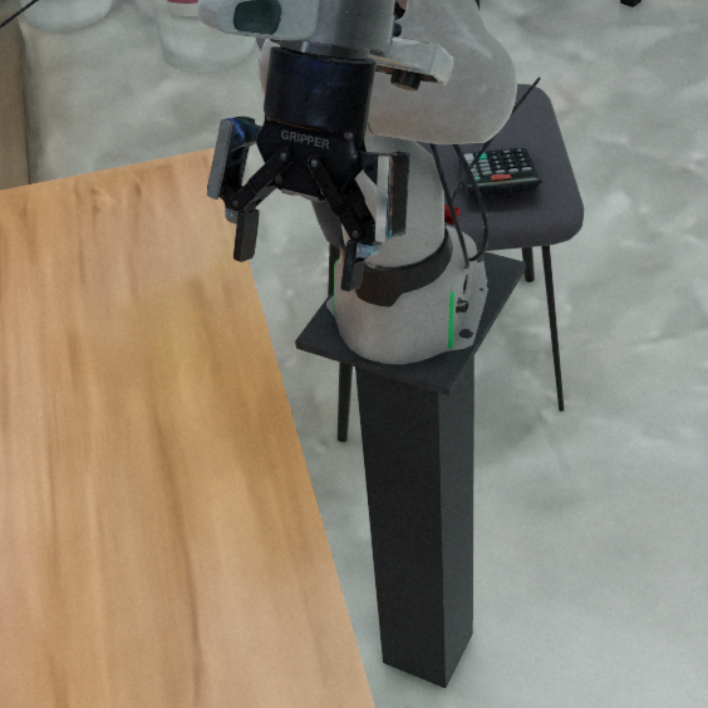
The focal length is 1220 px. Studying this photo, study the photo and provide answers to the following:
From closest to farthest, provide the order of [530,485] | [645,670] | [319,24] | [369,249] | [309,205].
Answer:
[319,24]
[369,249]
[645,670]
[530,485]
[309,205]

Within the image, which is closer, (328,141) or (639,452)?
(328,141)

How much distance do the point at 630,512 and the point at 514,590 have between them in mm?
267

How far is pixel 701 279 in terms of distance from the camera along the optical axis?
2.57 m

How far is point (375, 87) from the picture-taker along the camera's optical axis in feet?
3.75

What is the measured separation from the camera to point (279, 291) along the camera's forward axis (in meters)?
2.63

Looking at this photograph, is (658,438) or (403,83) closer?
(403,83)

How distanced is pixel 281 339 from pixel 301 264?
0.24 metres

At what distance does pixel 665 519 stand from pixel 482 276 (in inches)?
34.20

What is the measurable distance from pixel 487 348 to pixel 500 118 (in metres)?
1.34

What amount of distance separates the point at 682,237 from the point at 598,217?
0.19 meters

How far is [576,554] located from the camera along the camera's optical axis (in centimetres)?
210.3

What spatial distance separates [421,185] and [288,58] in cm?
43.5

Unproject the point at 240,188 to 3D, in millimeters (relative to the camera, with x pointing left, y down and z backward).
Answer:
(83, -121, -896)

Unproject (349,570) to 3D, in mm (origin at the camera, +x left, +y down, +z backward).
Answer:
(8, 374, -2111)

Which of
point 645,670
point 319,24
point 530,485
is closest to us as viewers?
point 319,24

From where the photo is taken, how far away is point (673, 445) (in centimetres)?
226.0

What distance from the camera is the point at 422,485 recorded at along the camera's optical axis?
1.59 meters

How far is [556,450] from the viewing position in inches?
89.38

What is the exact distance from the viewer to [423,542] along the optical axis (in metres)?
1.68

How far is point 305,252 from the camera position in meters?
2.72

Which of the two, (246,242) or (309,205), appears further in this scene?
(309,205)

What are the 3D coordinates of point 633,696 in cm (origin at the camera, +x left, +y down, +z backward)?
(-43.5, 53.3, -190.9)
